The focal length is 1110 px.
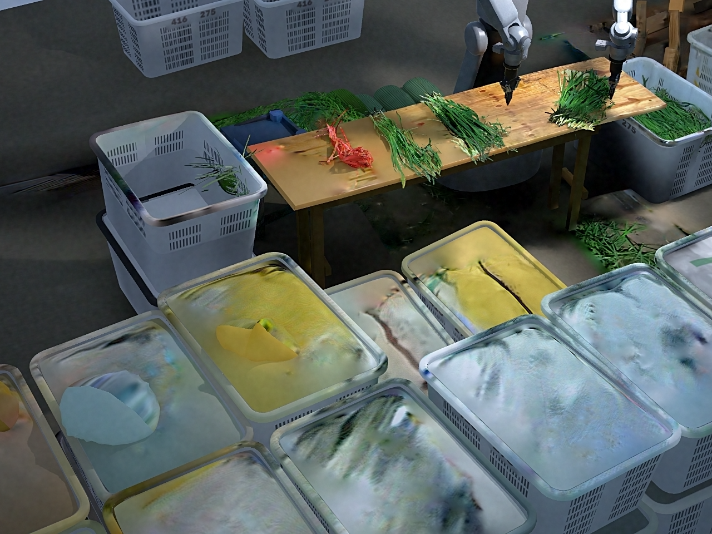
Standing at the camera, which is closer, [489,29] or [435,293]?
[435,293]

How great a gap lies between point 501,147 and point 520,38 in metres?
0.44

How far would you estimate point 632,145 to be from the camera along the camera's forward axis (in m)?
5.14

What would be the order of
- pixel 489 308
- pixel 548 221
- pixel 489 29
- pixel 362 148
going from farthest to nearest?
pixel 548 221, pixel 489 29, pixel 362 148, pixel 489 308

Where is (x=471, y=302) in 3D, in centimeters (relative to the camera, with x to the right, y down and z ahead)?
(42.5, 13.0, 408.5)

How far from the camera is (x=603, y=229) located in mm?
5036

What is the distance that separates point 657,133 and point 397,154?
1.39 m

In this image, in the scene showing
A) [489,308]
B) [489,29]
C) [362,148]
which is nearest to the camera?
[489,308]

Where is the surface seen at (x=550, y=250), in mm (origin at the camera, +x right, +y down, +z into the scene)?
(858, -72, 4919)

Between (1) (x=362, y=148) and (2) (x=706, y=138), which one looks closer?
(1) (x=362, y=148)

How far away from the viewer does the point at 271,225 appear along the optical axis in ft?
16.57

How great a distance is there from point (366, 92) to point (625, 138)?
1473 mm

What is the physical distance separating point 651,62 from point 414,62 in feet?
4.42

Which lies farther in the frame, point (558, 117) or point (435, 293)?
point (558, 117)

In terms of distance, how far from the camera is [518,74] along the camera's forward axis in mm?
6107

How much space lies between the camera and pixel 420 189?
5271mm

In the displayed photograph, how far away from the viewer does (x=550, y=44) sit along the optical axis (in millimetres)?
6363

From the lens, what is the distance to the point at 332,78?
238.95 inches

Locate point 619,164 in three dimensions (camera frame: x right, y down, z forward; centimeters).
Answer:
(124.8, -48.4, 528.1)

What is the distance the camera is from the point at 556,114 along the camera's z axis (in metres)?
4.63

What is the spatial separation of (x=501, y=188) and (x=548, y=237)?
0.41m

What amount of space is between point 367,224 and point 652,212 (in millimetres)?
1313

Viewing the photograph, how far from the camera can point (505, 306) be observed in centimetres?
405.9
